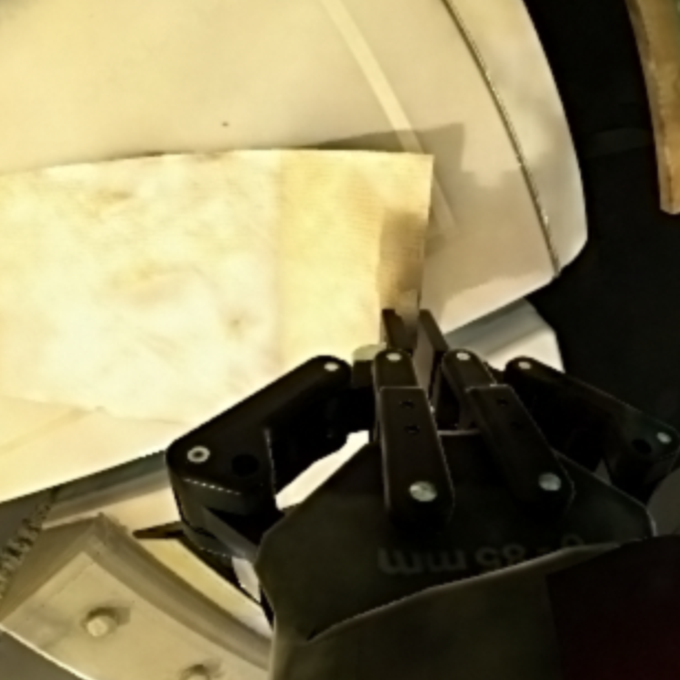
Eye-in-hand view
Question: Farther one, point [325, 162] or the white paper towel near [155, 270]? Return JSON.
Answer: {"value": "white paper towel near [155, 270]"}

Question: Tell me how far into the scene the appliance panel near [546, 137] sits, measured from the camera. Use millimeters. Return JSON.
Answer: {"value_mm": 171}

Question: Tell me the distance from the viewpoint to point [491, 76]. Use millimeters. Return JSON.
Answer: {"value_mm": 157}

Question: What is the distance between the camera and point [213, 374] (millimeters)? Return JSON.
Answer: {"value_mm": 221}

Question: How far apart are the appliance panel near [546, 137] and the white paper towel near [155, 270] in real space, point to point (millimeters)? Return JSON.
Answer: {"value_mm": 199}

